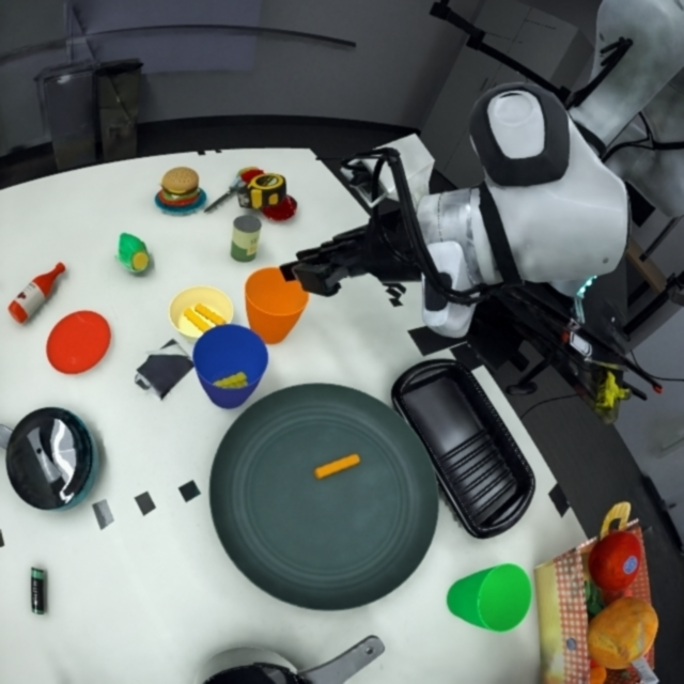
### Need depth of the large grey plate @ column 332, row 553 from the camera.
A: 7.7 inches B: 12.5 inches C: 4.7 inches
B

### Find the distance between the round cookware @ column 32, row 470 and the camera.
A: 6.4 inches B: 9.2 inches
B

### Need depth of the red tomato @ column 616, row 575 from the camera.
A: 19.3 inches B: 10.1 inches
B

